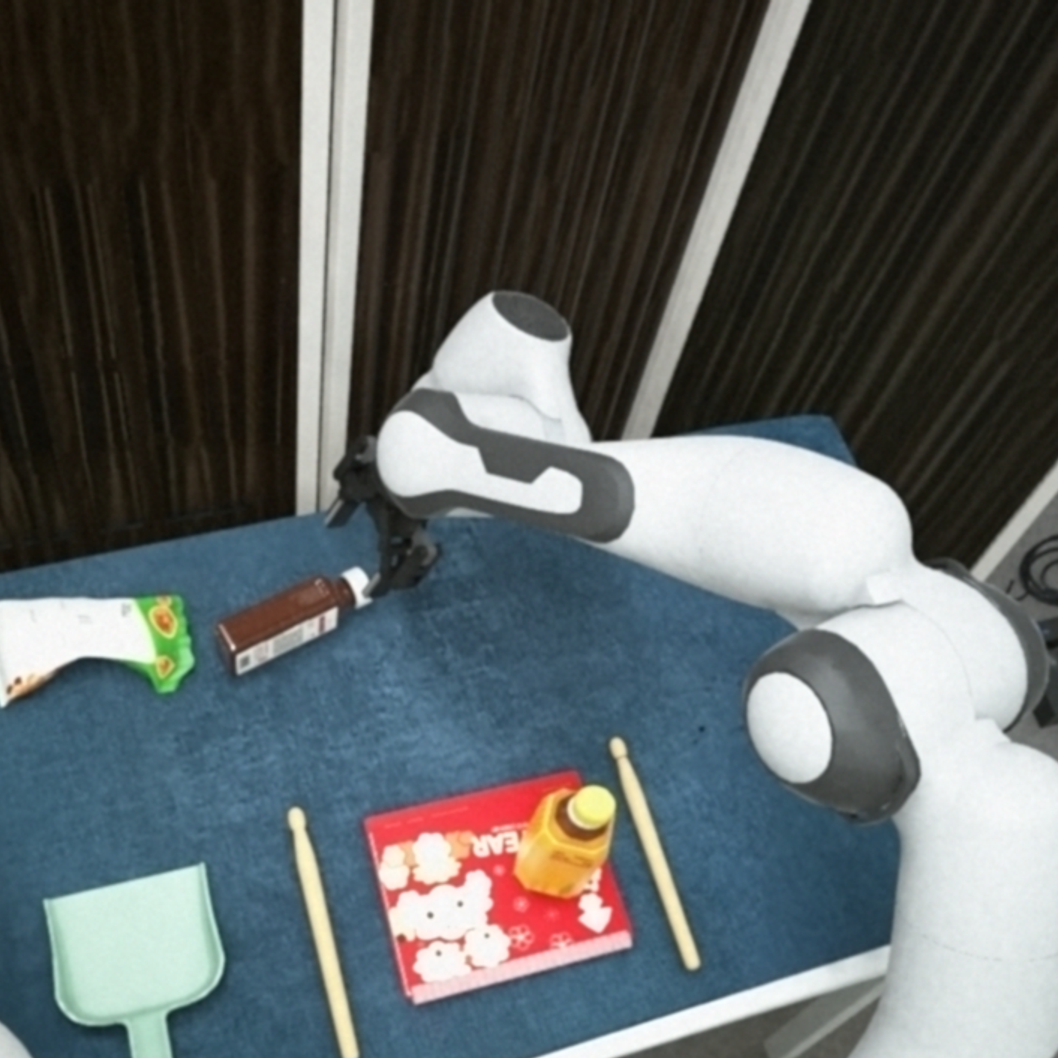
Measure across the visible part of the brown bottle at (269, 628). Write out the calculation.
Real size ≈ 14.6 cm
Edges: (217, 654), (352, 588)
Size in the image = √((352 − 217)² + (654 − 588)²) = 150 px
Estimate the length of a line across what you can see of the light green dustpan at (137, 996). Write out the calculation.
Real size ≈ 13.1 cm
Edges: (64, 1012), (218, 979)
Size in the image = √((218 − 64)² + (1012 − 979)²) = 157 px
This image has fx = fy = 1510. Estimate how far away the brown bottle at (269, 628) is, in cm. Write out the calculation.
Distance from the camera = focal length × real size ÷ size in the image = 1510 × 14.6 ÷ 150 = 147.0 cm
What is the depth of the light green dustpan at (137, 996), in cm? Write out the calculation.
Distance from the camera = focal length × real size ÷ size in the image = 1510 × 13.1 ÷ 157 = 126.0 cm
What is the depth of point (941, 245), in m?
1.699
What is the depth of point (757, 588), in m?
0.975
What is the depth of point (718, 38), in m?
1.504
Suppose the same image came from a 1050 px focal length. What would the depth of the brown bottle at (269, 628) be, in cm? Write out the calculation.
Distance from the camera = focal length × real size ÷ size in the image = 1050 × 14.6 ÷ 150 = 102.2 cm
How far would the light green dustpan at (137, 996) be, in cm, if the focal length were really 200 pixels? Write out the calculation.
Distance from the camera = focal length × real size ÷ size in the image = 200 × 13.1 ÷ 157 = 16.7 cm
